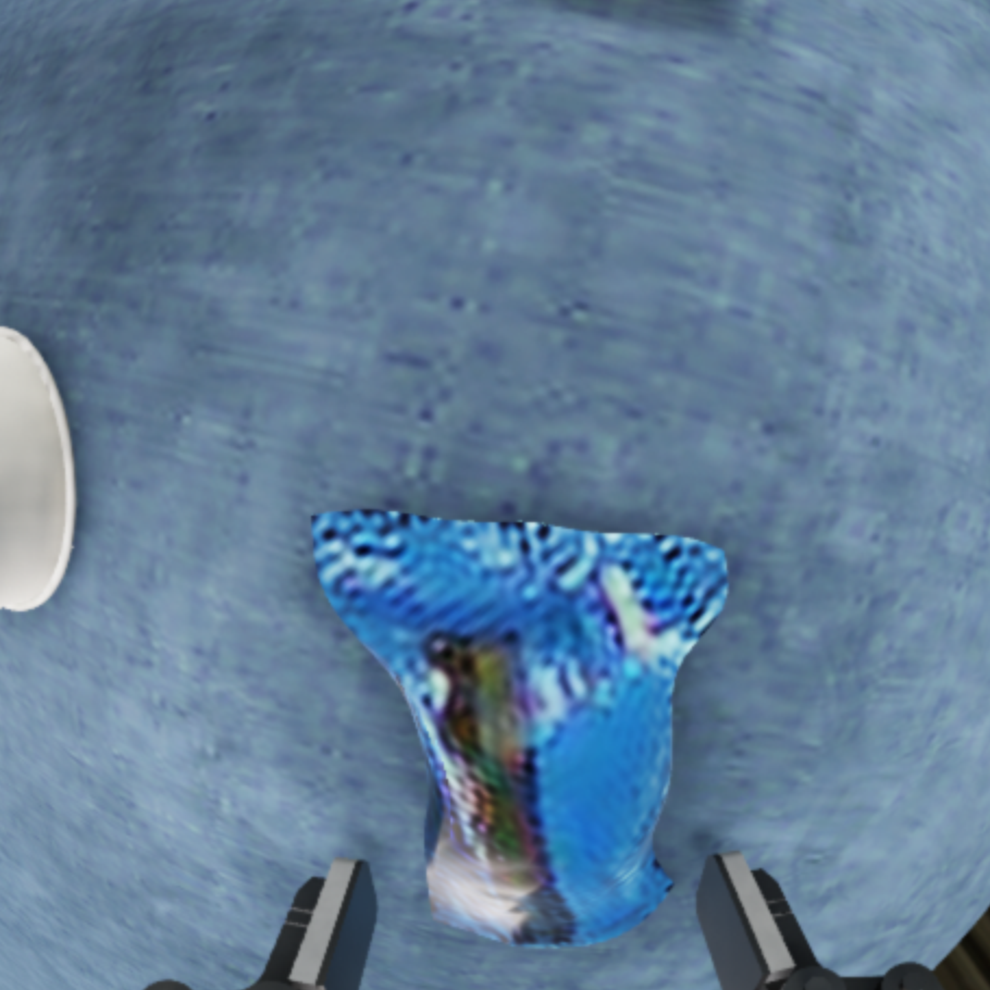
(1) distance left right from fingers to pixel (220, 673) (inches)? A rough figure will do.
Solution: left by 3
(2) How far do you have to raise or lower the gripper, in its own frame, to point straight at pixel (220, 673) (inches)? A rough figure will do.
Solution: up by 2
(3) Give me the range from the camera to pixel (220, 673). Report lengths in inches. A rough figure will do.
Solution: 4
(4) How far apart are the jaw tips and pixel (484, 438) (inches)? A rough figure will do.
Solution: 4
